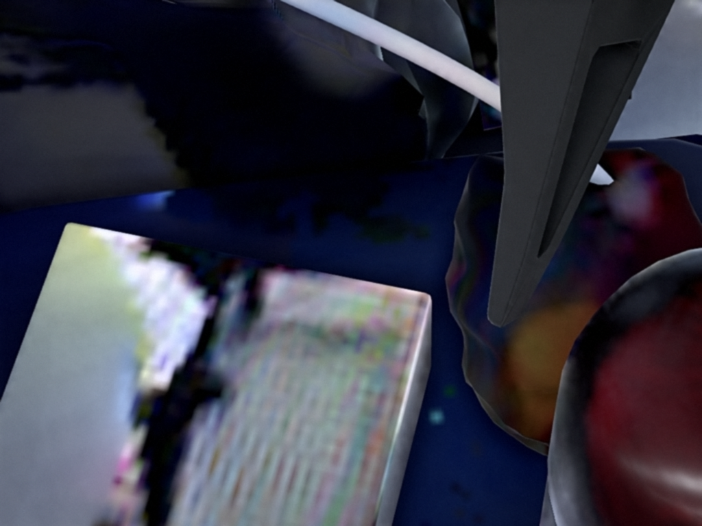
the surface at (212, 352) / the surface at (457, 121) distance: 154 mm
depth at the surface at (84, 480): 490 mm
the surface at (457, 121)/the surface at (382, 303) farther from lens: The surface at (457, 121)
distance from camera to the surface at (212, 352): 507 mm
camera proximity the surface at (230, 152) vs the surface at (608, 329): The surface at (608, 329)
